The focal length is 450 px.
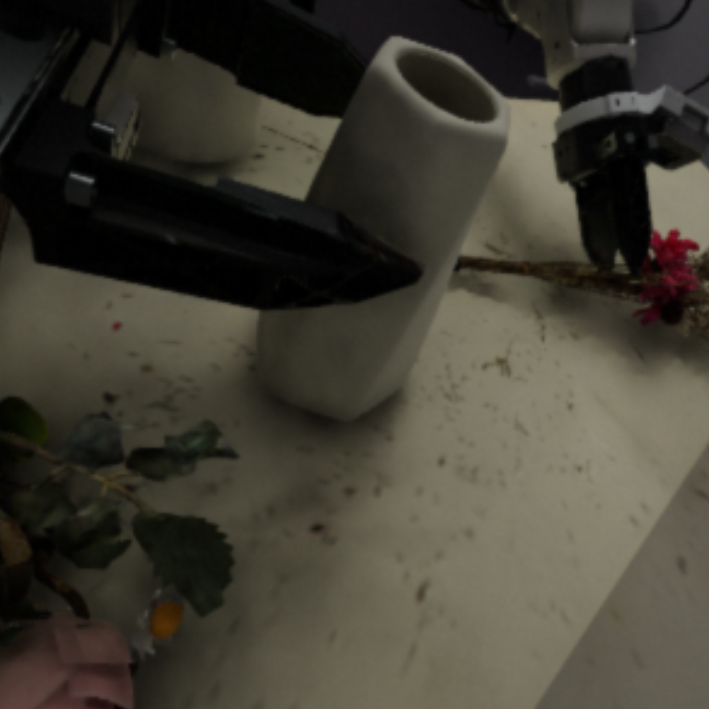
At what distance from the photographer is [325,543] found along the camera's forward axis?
0.192 m

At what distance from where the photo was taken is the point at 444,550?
19.7cm

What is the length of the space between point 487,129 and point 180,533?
139 mm

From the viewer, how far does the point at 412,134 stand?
112 millimetres

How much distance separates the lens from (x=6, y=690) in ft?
0.413

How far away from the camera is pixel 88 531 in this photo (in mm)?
150

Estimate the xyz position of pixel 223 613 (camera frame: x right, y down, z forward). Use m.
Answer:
(-0.033, 0.084, 0.177)

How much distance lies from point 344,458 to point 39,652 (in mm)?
105

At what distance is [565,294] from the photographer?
30.5 cm

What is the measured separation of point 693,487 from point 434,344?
19.3 cm

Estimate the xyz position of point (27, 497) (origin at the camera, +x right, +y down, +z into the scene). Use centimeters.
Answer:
(-7.6, 3.6, 15.9)

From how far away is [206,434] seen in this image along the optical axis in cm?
16.2

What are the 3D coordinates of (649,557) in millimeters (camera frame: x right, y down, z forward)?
(165, 110, 211)

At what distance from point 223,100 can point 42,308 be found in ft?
0.413

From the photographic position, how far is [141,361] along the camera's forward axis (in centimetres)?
21.8

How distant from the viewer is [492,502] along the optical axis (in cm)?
21.1
